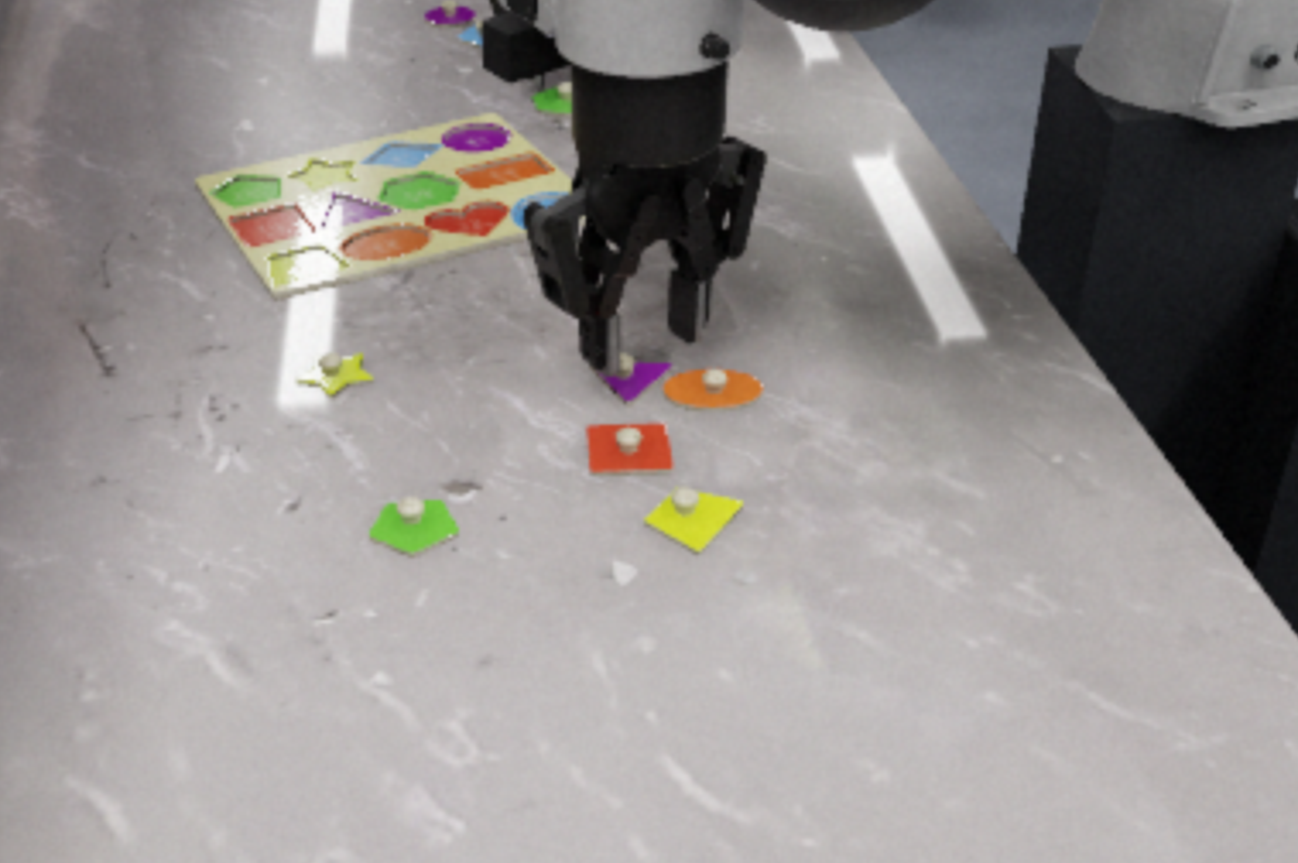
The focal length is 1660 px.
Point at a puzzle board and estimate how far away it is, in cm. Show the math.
Pixel: (409, 200)
Opposite edges: (233, 240), (557, 168)
Size in the image = √((557 - 233)² + (240 - 168)²) = 332 px
Physical size ≈ 22.6 cm
Distance = focal length × physical size / size in the image = 1660 × 22.6 / 332 = 113.0 cm
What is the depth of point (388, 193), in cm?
109.7
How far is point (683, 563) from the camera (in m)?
0.768
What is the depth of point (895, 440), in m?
0.841
